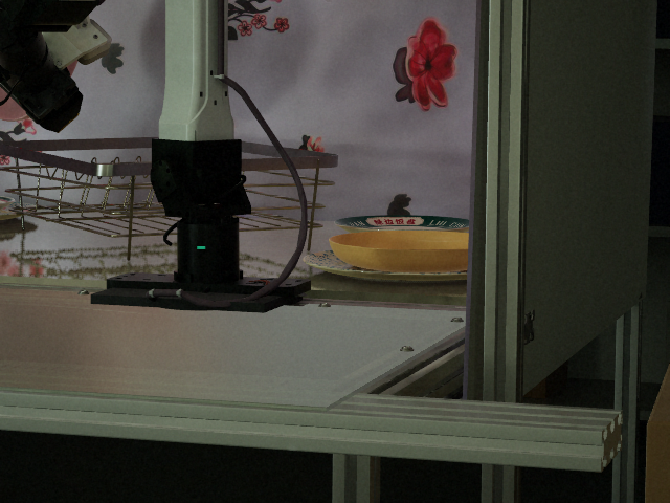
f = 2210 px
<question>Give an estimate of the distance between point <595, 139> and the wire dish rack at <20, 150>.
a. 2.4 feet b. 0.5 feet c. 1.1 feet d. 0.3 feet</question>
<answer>a</answer>
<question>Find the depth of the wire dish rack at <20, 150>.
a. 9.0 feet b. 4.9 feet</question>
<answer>a</answer>
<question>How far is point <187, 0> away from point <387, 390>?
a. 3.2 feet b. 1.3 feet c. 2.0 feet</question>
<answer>c</answer>
